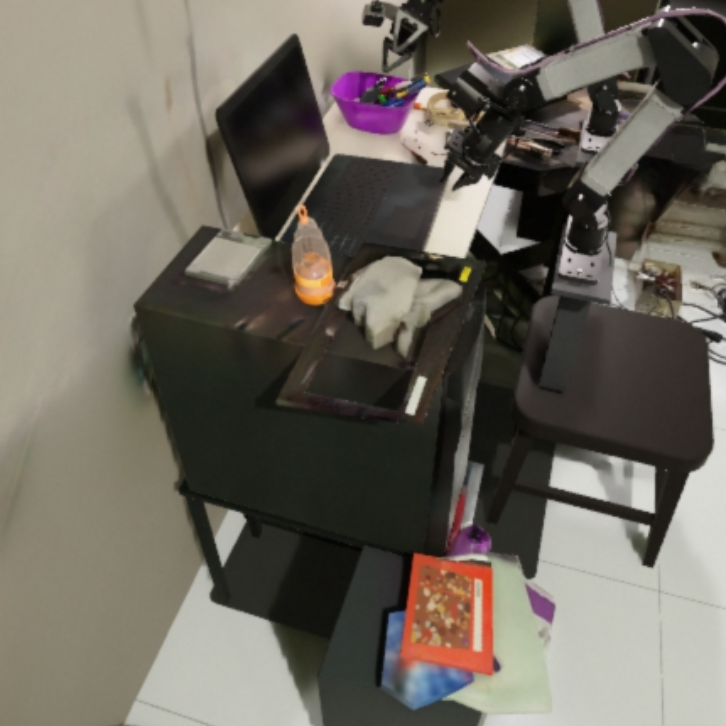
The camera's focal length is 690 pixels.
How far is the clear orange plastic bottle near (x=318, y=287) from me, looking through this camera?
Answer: ~93.6 centimeters
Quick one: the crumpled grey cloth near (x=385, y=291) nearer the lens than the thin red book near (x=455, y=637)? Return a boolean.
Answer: true
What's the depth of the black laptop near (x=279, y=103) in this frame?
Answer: ~124.3 centimeters
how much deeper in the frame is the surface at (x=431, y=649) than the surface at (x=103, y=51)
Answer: ~14.0 centimeters
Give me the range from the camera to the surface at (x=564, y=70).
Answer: ~101.5 centimeters
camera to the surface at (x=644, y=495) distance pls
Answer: ~182.1 centimeters
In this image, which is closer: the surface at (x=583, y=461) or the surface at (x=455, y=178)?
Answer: the surface at (x=455, y=178)
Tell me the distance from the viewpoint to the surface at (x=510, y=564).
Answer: ~117.9 centimeters
